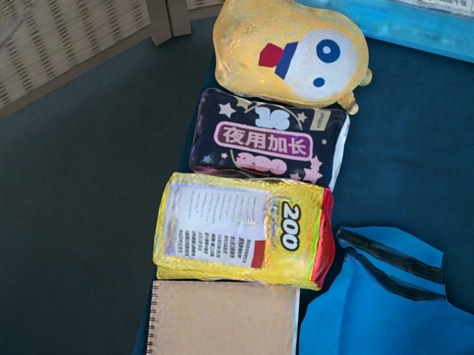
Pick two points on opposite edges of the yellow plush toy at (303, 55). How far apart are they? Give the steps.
Real size: about 16.6 cm
Opposite edges: (212, 37), (368, 68)
Apparent size = sqrt((368 - 212)^2 + (68 - 37)^2) = 159 px
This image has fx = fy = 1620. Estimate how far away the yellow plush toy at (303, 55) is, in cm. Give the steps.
Distance = focal length * real size / apparent size = 1620 * 16.6 / 159 = 169.1 cm
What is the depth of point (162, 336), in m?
1.641
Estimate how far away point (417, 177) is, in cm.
169.7
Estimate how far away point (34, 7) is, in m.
2.271
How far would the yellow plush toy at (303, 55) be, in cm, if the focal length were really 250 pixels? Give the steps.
Distance = focal length * real size / apparent size = 250 * 16.6 / 159 = 26.1 cm
